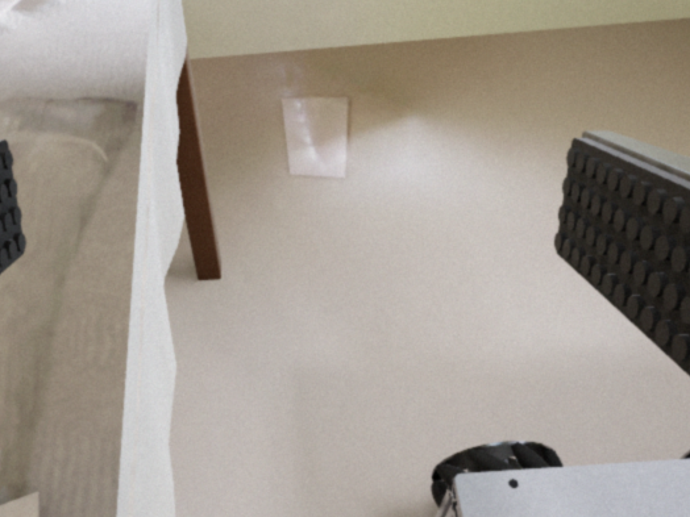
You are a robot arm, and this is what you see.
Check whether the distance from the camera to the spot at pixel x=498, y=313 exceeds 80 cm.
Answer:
yes
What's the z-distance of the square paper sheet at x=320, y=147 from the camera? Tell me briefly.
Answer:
Depth: 151.6 cm.
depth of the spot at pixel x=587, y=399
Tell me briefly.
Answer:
113.8 cm, roughly.
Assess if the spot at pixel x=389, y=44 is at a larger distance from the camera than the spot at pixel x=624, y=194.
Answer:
yes
